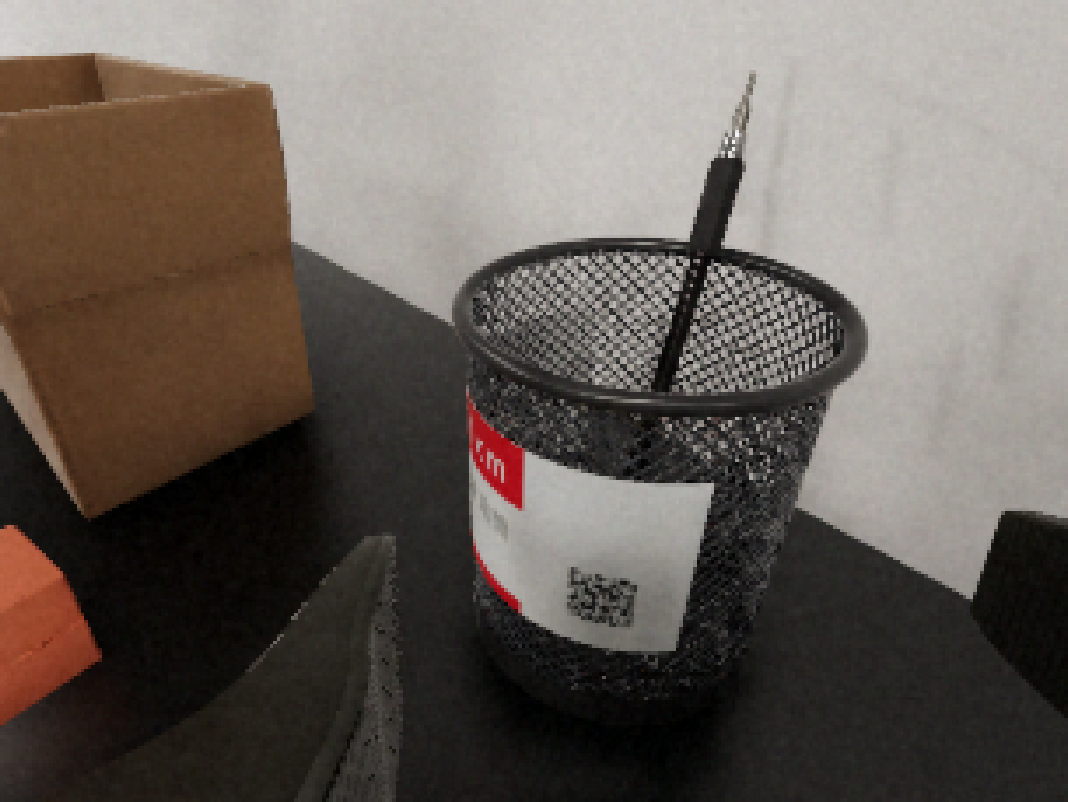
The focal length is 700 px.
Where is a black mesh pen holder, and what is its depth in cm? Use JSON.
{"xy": [611, 614], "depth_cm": 15.8}
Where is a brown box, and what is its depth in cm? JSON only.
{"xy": [173, 250], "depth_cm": 23.1}
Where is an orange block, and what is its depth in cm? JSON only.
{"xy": [26, 635], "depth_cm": 18.4}
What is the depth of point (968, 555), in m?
0.240
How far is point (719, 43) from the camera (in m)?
0.246
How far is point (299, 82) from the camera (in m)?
0.485
